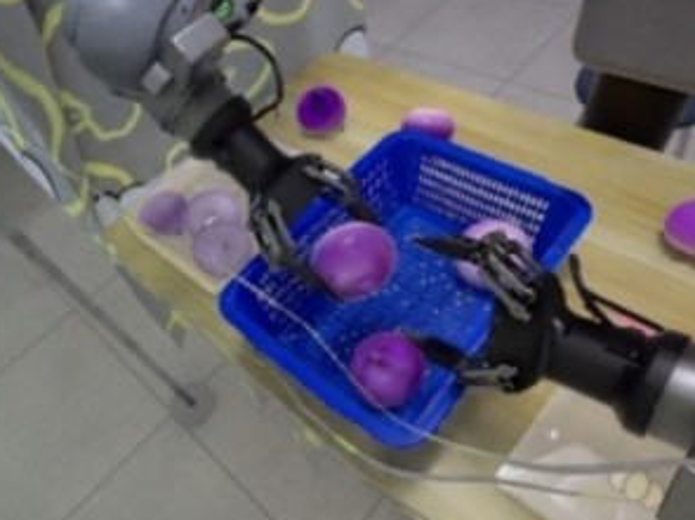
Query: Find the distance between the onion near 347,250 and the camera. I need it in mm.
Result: Roughly 417 millimetres.
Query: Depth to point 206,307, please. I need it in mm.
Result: Roughly 636 millimetres.
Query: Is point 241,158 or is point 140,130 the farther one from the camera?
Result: Point 140,130.
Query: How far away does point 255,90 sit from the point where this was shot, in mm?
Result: Roughly 912 millimetres.
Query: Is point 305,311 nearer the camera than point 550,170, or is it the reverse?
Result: Point 305,311.
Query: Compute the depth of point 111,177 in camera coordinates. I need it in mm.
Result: Roughly 742 millimetres.
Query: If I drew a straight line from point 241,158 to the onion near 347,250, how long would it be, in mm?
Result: Roughly 121 millimetres.
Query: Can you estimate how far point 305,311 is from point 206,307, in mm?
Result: Roughly 144 millimetres.
